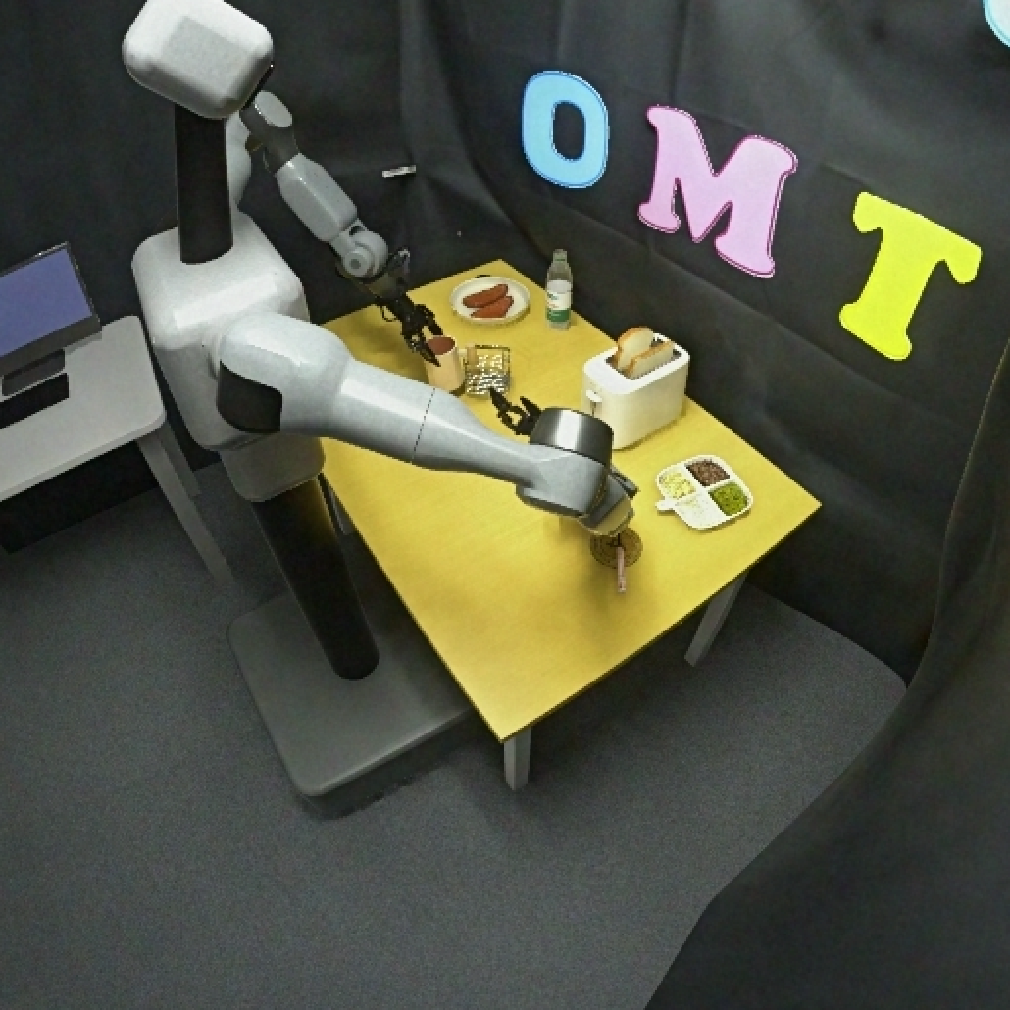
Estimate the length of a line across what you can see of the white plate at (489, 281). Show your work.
Actual span ≈ 21.5 cm
Edge pixels: (451, 301), (529, 301)
Span in the image = 529 - 451 = 78 px
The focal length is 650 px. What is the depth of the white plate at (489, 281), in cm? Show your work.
Distance = focal length × actual span / span in the image = 650 × 21.5 / 78 = 179.2 cm
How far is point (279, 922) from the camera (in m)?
1.202
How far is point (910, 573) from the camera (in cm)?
144.9
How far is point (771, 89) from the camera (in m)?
1.036
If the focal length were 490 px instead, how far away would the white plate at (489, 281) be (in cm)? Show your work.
Distance = focal length × actual span / span in the image = 490 × 21.5 / 78 = 135.1 cm
